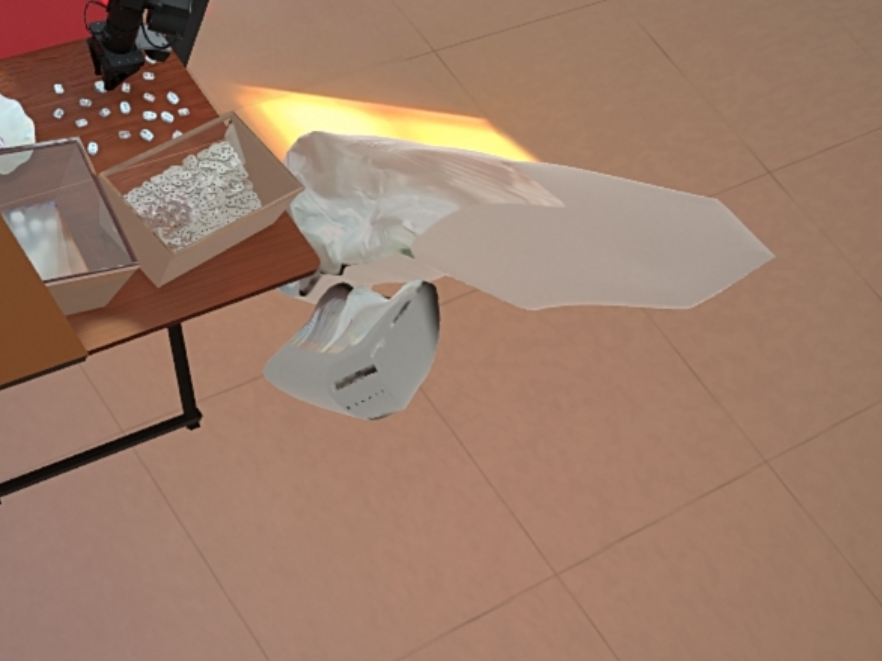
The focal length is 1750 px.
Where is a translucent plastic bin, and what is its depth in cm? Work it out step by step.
Location: (152, 250)
Edge pixels: (179, 135), (231, 246)
Size in pixels = sqrt((231 - 179)^2 + (246 - 135)^2) = 123 px
Actual size ≈ 20.0 cm
Depth = focal length * actual size / size in pixels = 1750 * 20.0 / 123 = 284.6 cm
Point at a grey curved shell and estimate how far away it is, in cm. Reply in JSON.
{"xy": [348, 372], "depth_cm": 304.5}
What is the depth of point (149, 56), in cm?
296.2
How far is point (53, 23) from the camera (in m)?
3.269
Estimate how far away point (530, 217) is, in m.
3.342
